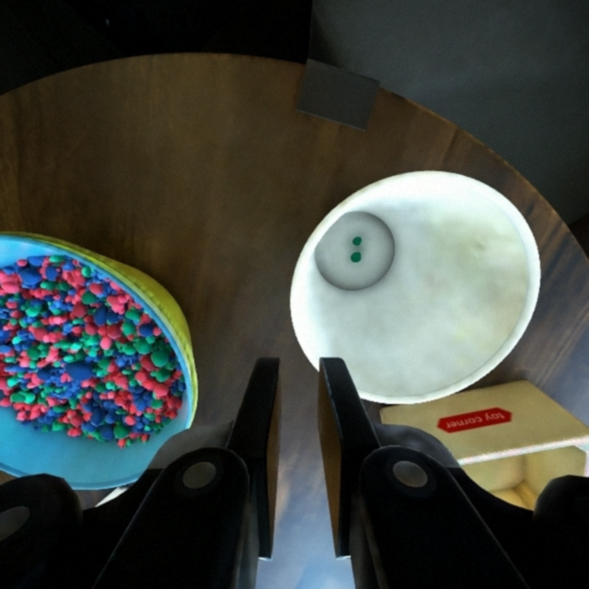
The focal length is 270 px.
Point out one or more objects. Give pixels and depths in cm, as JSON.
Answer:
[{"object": "white cup", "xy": [452, 239], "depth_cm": 12.9}]

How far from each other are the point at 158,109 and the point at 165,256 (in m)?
0.10

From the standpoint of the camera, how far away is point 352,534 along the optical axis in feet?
0.14

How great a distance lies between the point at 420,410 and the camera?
235mm

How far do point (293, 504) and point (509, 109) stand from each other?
0.99 metres

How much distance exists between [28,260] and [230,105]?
16.1cm

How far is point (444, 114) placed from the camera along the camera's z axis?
2.325 feet

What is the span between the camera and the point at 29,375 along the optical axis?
0.19 m

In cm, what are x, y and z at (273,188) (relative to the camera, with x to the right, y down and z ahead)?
(-1.5, -7.5, 19.1)

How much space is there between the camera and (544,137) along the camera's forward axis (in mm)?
721

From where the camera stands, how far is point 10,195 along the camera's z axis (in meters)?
0.20

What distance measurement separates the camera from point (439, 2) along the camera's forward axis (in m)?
0.64

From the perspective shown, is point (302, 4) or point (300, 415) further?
point (302, 4)

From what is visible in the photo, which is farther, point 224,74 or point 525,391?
point 525,391

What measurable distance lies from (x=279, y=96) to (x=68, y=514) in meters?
0.21

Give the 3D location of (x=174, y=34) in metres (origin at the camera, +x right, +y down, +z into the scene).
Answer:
(-0.446, -0.965, 1.003)

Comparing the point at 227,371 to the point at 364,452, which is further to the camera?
the point at 227,371

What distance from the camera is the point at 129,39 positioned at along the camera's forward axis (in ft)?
2.08
